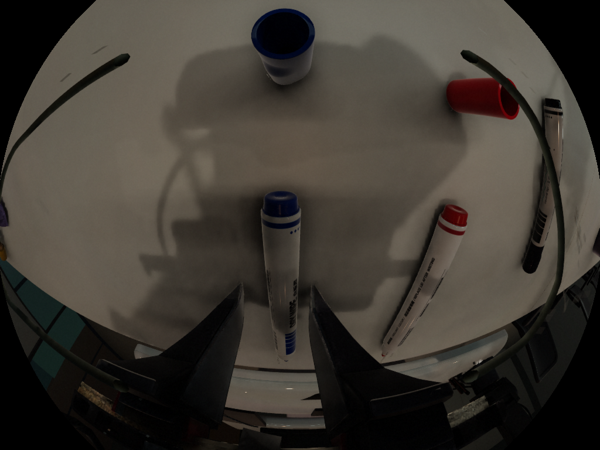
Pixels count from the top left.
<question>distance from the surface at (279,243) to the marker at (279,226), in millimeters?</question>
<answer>7</answer>
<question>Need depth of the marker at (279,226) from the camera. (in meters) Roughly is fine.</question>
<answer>0.07</answer>
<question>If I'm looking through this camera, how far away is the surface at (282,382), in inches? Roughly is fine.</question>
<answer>9</answer>
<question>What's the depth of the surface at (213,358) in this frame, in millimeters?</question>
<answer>64</answer>
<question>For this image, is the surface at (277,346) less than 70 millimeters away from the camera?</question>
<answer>no</answer>
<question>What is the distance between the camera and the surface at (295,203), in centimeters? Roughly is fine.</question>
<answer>8</answer>
